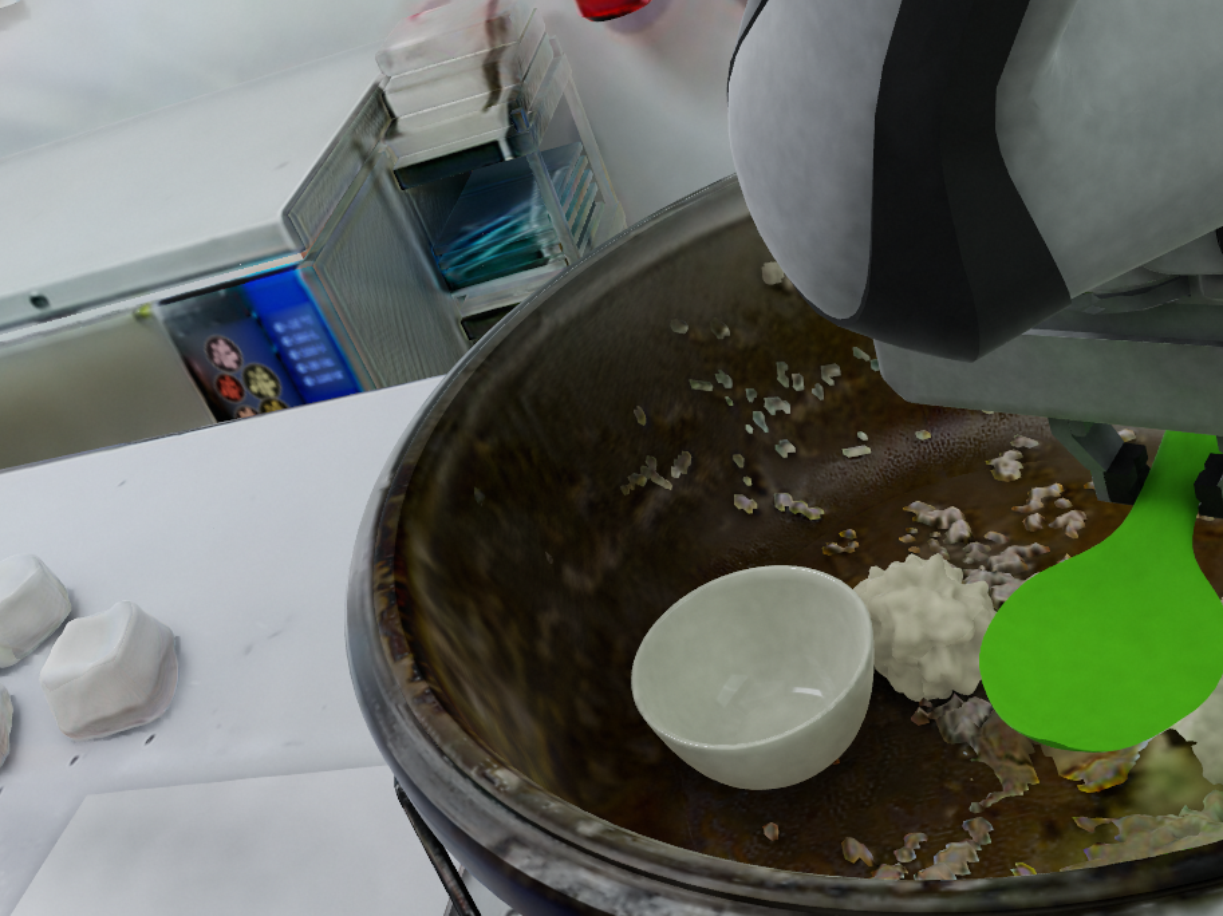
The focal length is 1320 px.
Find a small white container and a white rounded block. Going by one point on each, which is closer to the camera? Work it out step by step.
Small white container: pixel (732, 693), depth ≈ 63.3 cm
White rounded block: pixel (115, 664), depth ≈ 81.4 cm
Comparison: 63.3 < 81.4
Closer: small white container
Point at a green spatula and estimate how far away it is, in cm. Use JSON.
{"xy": [1111, 615], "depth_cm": 45.4}
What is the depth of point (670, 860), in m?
0.347
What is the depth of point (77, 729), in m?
0.828
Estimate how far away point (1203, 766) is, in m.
0.531
